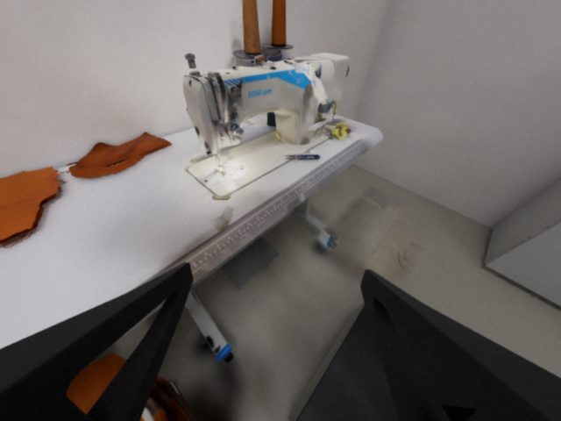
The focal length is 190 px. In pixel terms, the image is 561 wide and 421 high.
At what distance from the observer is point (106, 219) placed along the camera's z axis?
38.5 centimetres

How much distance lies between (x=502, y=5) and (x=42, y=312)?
1.92 metres

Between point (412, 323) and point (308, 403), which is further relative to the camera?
point (308, 403)

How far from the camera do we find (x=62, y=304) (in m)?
0.27

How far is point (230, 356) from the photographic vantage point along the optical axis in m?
0.77

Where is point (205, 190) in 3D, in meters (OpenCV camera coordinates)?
(-0.184, -0.048, 0.455)

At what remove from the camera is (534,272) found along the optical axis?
3.132 feet

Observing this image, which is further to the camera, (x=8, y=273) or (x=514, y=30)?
(x=514, y=30)

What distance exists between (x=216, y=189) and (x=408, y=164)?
1656 mm

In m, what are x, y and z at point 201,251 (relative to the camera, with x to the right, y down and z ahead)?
(-0.147, 0.075, 0.343)

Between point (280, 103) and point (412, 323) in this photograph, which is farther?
point (280, 103)

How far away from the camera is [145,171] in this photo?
0.50m

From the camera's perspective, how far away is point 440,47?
1.10m

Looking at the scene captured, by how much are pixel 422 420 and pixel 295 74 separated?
564 mm

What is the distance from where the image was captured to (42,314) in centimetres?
26.5

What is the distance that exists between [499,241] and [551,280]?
258mm

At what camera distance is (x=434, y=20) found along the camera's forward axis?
3.498 ft
